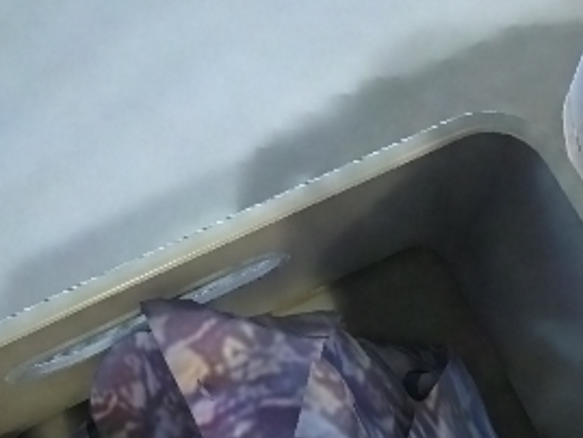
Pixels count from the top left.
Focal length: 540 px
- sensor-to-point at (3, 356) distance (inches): 6.9
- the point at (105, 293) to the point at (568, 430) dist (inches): 8.3
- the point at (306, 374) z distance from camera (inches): 6.7
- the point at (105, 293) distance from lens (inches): 6.5
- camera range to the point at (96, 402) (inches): 8.7
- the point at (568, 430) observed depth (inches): 9.6
